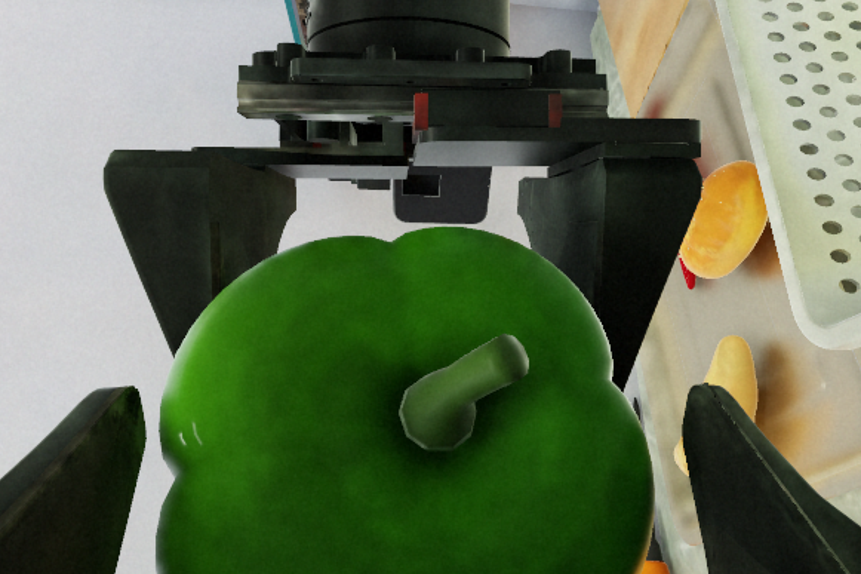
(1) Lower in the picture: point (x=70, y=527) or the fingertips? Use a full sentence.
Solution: Point (x=70, y=527) is lower in the picture.
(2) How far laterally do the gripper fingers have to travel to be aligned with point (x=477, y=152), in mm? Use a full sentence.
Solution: The side-to-side move that centers the gripper on point (x=477, y=152) is 13 mm right.
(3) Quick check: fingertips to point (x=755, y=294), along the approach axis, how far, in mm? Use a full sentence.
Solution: The forward offset of point (x=755, y=294) from the gripper's fingertips along the gripper's pointing direction is 266 mm.
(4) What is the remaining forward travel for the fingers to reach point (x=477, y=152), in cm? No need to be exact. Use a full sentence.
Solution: Moving straight along its axis, the tool tip reaches the level of point (x=477, y=152) after 5 cm.
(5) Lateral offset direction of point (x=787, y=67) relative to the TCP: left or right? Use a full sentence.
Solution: Compared with the jaws, point (x=787, y=67) is off to the right.
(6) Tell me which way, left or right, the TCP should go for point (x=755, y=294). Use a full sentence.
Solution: Aligning the TCP with point (x=755, y=294) requires a shift to the right.
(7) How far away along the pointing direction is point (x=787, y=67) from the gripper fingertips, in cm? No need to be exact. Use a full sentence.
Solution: Along the gripper's pointing direction, point (x=787, y=67) lies ahead of the fingertips by 18 cm.
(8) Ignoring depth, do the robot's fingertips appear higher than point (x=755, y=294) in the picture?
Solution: No.
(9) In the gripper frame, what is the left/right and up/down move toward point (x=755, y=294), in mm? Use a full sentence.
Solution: The alignment correction needed for point (x=755, y=294) in the gripper's own frame is 203 mm right and 89 mm down.
